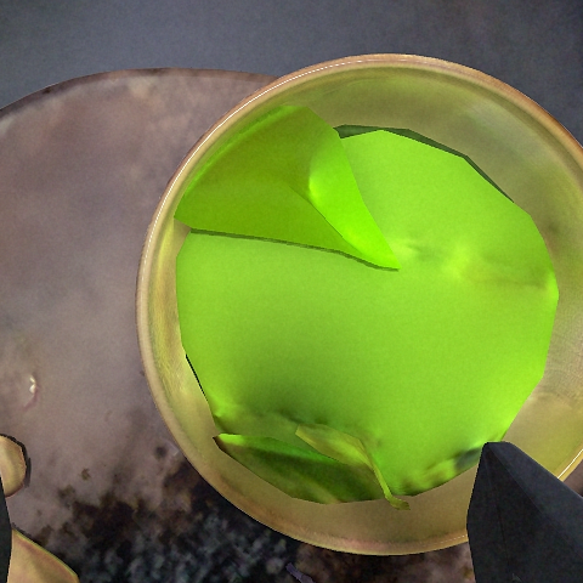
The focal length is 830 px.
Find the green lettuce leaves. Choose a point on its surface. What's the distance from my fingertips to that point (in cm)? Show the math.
Where the fingertips would meet: pixel (237, 488), depth ≈ 9.9 cm
Green lettuce leaves: pixel (323, 360), depth ≈ 20.4 cm
Ahead = object depth - fingertip depth = 20.4 - 9.9 = 10.5 cm
Right of the fingertips ≈ 2.3 cm
Down from the fingertips ≈ -0.7 cm
Total distance = √(ahead² + right² + down²) = √(10.5² + 2.3² + (-0.7)²) = 10.8 cm
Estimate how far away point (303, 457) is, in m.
0.20
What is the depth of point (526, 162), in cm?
20.8
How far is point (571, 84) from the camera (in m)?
0.32
